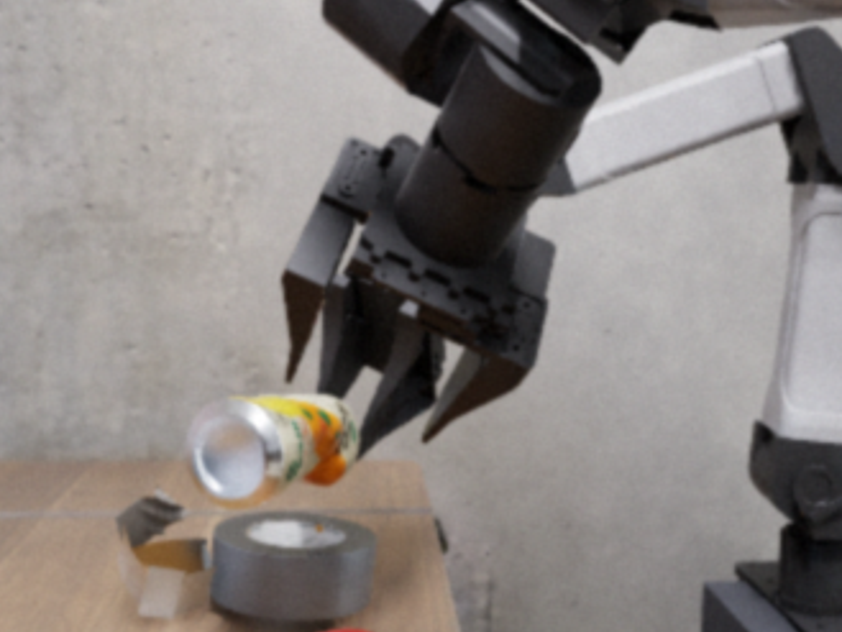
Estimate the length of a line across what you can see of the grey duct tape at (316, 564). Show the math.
Physical size ≈ 19.5 cm
Opposite edges: (120, 549), (373, 570)
Size in pixels = sqrt((373 - 120)^2 + (570 - 549)^2) = 254 px
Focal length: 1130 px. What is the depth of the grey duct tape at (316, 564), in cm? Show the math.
Distance = focal length * physical size / size in pixels = 1130 * 19.5 / 254 = 86.8 cm
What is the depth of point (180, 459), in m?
1.38
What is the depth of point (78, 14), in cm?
132.9
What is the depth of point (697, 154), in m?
1.38
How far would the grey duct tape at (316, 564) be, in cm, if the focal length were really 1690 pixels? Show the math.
Distance = focal length * physical size / size in pixels = 1690 * 19.5 / 254 = 129.7 cm
